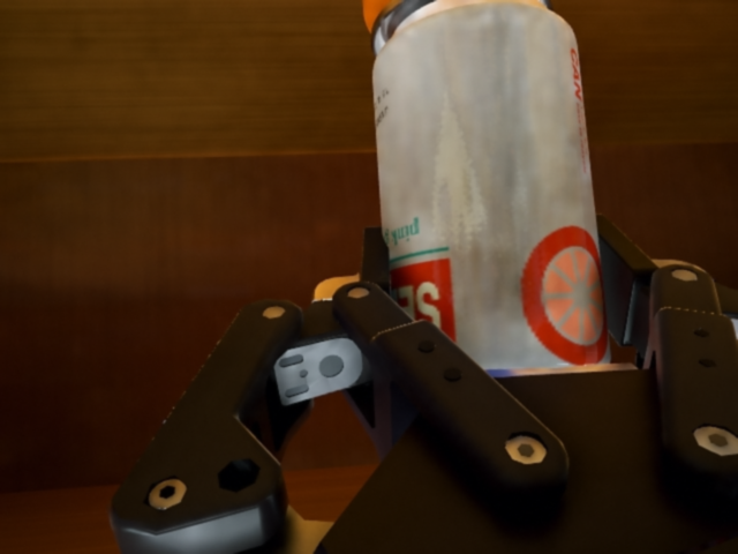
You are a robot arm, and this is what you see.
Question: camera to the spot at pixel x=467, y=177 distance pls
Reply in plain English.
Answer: Measured from the camera, the spot at pixel x=467, y=177 is 13.1 centimeters away.

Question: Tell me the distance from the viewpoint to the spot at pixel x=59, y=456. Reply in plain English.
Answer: The z-distance from the camera to the spot at pixel x=59, y=456 is 47.8 centimeters.

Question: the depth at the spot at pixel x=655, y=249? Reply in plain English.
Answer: The z-distance from the camera to the spot at pixel x=655, y=249 is 55.3 centimeters.

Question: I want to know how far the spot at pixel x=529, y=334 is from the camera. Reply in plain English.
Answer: Along the camera's viewing axis, the spot at pixel x=529, y=334 is 12.5 centimeters out.

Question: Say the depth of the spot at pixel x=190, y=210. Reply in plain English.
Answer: Measured from the camera, the spot at pixel x=190, y=210 is 52.0 centimeters away.

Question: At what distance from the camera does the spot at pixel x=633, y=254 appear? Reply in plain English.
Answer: From the look of it, the spot at pixel x=633, y=254 is 13.8 centimeters from the camera.

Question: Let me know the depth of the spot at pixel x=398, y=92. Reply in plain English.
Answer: Relative to the camera, the spot at pixel x=398, y=92 sits at a depth of 14.4 centimeters.

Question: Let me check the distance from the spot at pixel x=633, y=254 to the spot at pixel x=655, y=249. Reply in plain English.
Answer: The distance from the spot at pixel x=633, y=254 to the spot at pixel x=655, y=249 is 47.0 centimeters.

